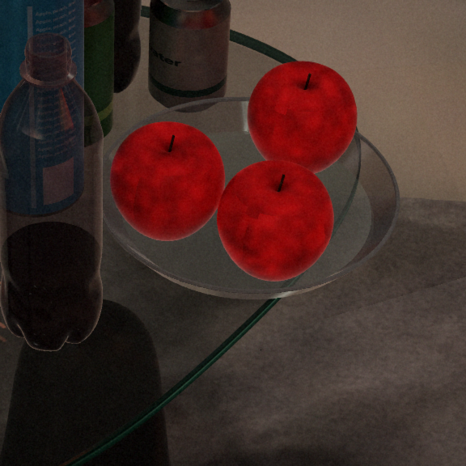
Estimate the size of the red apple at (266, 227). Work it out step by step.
Actual size ≈ 7.7 cm
Edges: (233, 261), (317, 177)
Apparent size = √((317 - 233)² + (261 - 177)²) = 119 px
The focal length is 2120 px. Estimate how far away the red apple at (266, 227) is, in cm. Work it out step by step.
Distance = focal length × actual size / apparent size = 2120 × 7.7 / 119 = 137.2 cm
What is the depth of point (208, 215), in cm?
140.2
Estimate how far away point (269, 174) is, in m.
1.377
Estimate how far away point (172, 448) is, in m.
1.813
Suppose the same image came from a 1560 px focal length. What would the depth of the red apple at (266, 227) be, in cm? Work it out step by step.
Distance = focal length × actual size / apparent size = 1560 × 7.7 / 119 = 100.9 cm
